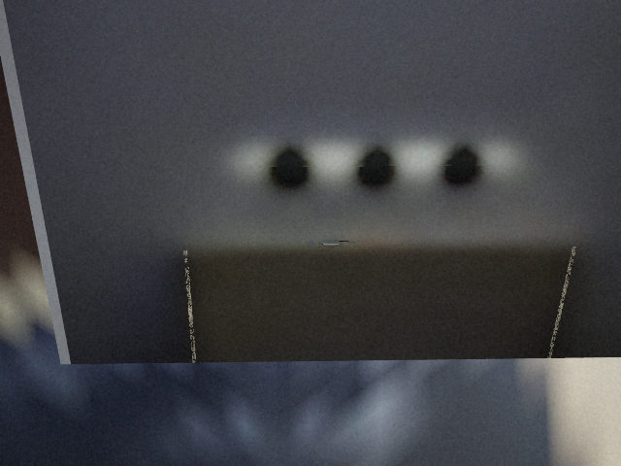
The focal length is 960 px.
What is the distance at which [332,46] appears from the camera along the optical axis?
3764mm

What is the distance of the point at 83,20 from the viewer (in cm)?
366.6

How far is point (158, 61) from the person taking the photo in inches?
148.80

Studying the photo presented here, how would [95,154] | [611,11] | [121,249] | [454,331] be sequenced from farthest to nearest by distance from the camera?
1. [454,331]
2. [121,249]
3. [95,154]
4. [611,11]

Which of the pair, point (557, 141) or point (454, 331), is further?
point (454, 331)

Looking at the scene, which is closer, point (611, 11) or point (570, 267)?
point (611, 11)

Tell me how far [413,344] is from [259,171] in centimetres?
126.7

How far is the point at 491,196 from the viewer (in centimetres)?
422.5

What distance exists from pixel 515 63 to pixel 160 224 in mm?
1672

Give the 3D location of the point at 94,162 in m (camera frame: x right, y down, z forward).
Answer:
(-0.912, -0.297, 4.050)

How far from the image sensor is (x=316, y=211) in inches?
166.94

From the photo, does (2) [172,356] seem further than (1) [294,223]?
Yes

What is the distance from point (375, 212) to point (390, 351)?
2.838 ft

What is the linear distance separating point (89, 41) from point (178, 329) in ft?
5.031

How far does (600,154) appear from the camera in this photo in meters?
4.112

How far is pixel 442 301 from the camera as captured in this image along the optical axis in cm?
458.4

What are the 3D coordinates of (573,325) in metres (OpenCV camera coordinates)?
(1.293, 0.455, 4.708)

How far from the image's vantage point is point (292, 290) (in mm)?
4512

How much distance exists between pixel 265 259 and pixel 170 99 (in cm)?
91.2

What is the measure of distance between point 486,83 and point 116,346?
7.143 ft

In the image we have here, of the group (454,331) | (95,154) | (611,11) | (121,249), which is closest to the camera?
(611,11)

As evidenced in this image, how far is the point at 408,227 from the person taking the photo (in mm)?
4312

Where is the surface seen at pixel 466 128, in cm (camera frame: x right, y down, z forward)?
(65.1, -43.6, 401.1)
